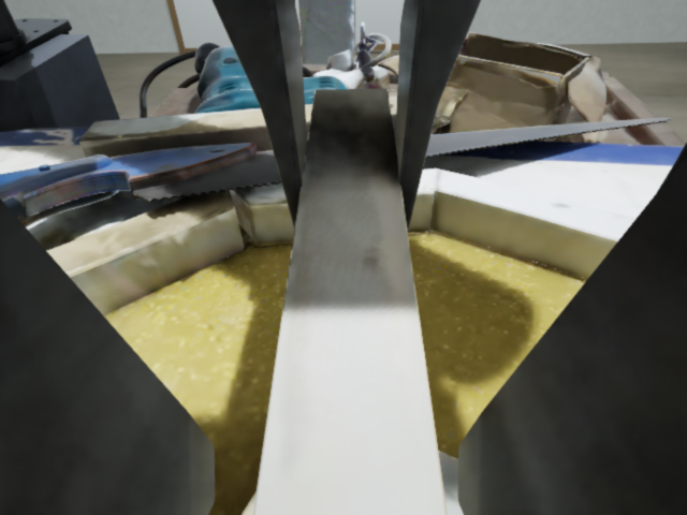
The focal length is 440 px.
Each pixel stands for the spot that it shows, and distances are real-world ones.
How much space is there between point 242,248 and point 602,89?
14.20 inches

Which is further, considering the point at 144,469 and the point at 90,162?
the point at 90,162

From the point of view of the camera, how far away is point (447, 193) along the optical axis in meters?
0.23

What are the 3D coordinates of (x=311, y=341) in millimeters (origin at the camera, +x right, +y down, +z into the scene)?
(-6, 15, 80)

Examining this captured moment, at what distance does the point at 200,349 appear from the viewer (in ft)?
0.62

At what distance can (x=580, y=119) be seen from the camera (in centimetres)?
48.9

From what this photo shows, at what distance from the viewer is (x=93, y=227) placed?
0.839 ft

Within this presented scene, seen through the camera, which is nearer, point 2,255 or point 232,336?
point 2,255

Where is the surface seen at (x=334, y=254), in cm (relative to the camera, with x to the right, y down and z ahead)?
(-0.2, -0.1, 9.7)

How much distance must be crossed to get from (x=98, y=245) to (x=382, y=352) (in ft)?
0.57

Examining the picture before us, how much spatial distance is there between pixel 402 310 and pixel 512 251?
164mm

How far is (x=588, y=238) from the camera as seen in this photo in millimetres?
204

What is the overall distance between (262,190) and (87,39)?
0.45 meters

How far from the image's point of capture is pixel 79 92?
519mm

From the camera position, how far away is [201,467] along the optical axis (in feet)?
0.27

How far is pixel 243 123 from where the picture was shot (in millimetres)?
298

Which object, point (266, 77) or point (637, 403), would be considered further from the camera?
point (266, 77)
